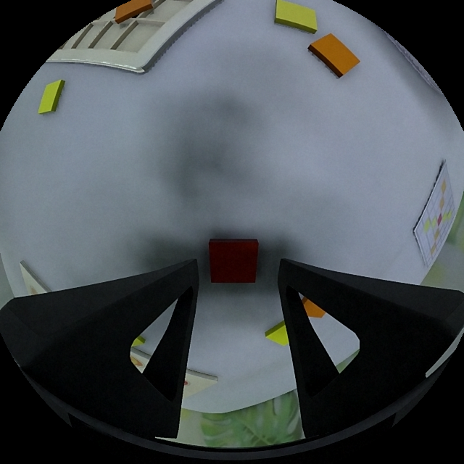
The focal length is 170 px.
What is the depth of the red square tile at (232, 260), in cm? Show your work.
Real size: about 2.6 cm
Endpoints: (209, 260), (257, 260)
Size in the image = 257 - 209 = 48 px
Distance = focal length * real size / size in the image = 170 * 2.6 / 48 = 9.2 cm
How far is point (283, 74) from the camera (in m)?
0.062
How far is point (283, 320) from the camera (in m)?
0.117
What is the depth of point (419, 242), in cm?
9.5
